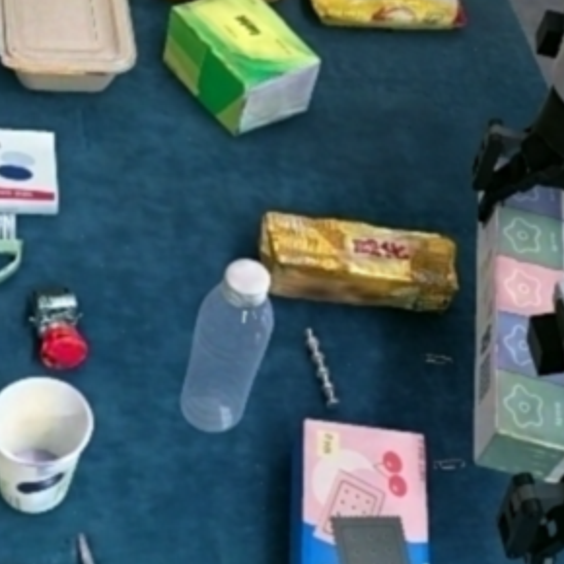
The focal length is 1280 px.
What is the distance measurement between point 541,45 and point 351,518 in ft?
1.276

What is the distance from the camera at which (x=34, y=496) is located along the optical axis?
94.4 cm

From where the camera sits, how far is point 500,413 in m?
0.920

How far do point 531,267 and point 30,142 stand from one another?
1.559 feet

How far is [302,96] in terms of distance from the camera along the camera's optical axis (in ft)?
4.196

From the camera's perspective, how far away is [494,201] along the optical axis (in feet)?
3.431

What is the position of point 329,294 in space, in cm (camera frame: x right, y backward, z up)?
(4.2, -114.4, -1.1)

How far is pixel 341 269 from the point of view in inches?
43.97

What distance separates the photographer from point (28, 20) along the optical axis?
124.0cm

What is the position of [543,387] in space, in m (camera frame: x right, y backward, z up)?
(0.190, -0.944, -0.077)

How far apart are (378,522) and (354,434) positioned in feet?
0.248

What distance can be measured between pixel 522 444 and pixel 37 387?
352mm

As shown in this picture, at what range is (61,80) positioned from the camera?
4.049 ft

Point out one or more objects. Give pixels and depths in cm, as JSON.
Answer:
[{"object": "golden snack package", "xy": [403, 281], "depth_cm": 112.7}]

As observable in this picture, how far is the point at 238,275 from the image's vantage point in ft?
3.030
